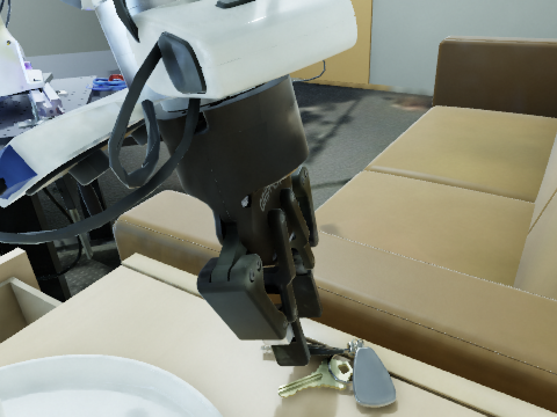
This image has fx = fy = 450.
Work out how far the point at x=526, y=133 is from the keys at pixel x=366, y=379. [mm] The real-world distance between the point at x=526, y=133 and the keys at pixel x=366, y=379 is approximately 1452 mm.
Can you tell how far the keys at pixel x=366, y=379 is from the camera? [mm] The camera sees the keys at pixel x=366, y=379 at a depth of 287 mm.
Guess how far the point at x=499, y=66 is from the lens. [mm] The picture puts the point at x=499, y=66 at a depth of 1694 mm.
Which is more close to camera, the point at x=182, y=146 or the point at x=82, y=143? Looking at the point at x=182, y=146 and the point at x=82, y=143, what sits nearer the lens is the point at x=182, y=146.
